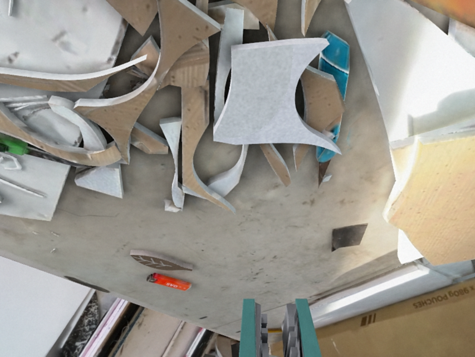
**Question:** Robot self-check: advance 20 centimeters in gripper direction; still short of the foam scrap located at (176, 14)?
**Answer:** No

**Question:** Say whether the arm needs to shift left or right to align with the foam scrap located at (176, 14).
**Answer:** Left

